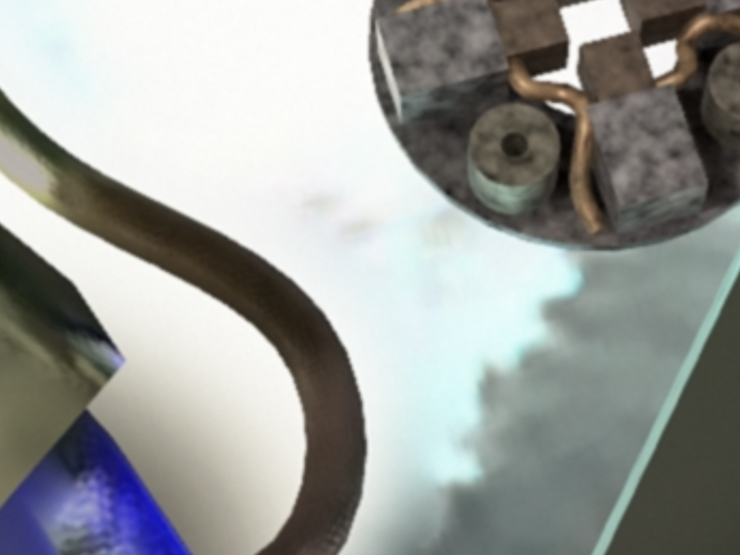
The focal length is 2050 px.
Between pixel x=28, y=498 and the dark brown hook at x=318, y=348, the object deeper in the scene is the dark brown hook at x=318, y=348.
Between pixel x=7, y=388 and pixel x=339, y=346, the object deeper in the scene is pixel x=339, y=346.
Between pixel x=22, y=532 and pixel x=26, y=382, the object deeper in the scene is pixel x=22, y=532.
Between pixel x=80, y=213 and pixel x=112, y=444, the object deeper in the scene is pixel x=80, y=213.
